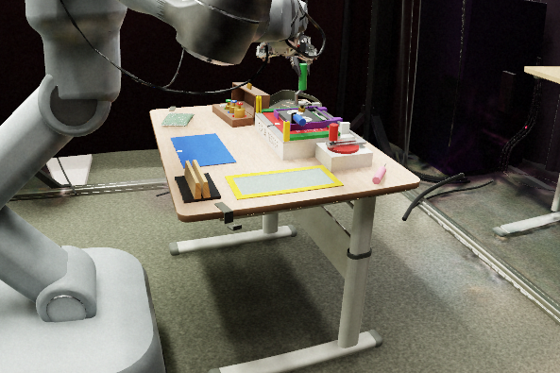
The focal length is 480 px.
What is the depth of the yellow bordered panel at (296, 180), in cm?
116.6
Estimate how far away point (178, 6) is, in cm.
54.2
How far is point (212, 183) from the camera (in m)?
1.090
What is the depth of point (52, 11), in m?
0.774
